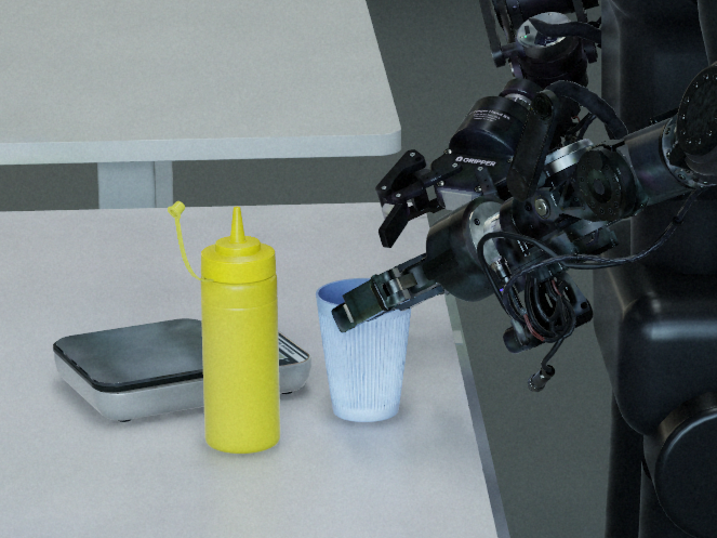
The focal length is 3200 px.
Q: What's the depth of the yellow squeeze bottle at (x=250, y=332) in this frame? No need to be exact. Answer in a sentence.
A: The image puts the yellow squeeze bottle at (x=250, y=332) at a depth of 2.6 m.
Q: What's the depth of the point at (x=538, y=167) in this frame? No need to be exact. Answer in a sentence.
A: The image puts the point at (x=538, y=167) at a depth of 2.5 m.
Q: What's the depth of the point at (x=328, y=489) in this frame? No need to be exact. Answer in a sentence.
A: The image puts the point at (x=328, y=489) at a depth of 2.6 m.
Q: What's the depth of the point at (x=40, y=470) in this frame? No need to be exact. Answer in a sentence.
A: The image puts the point at (x=40, y=470) at a depth of 2.6 m.
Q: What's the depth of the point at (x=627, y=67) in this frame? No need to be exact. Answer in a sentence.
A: The image puts the point at (x=627, y=67) at a depth of 2.6 m.
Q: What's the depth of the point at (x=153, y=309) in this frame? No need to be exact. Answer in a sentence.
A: The image puts the point at (x=153, y=309) at a depth of 3.0 m.
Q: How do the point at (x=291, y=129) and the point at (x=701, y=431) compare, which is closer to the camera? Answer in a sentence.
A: Of the point at (x=291, y=129) and the point at (x=701, y=431), the one in front from the camera's view is the point at (x=701, y=431).
